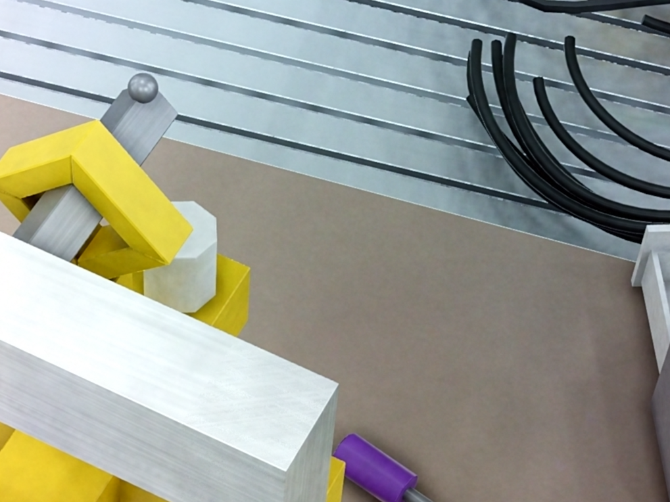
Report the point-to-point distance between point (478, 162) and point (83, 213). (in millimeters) About 821 mm.
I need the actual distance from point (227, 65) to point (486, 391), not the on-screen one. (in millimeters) About 372 mm.
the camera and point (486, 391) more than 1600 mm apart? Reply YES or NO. NO.
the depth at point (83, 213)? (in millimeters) About 399 mm.
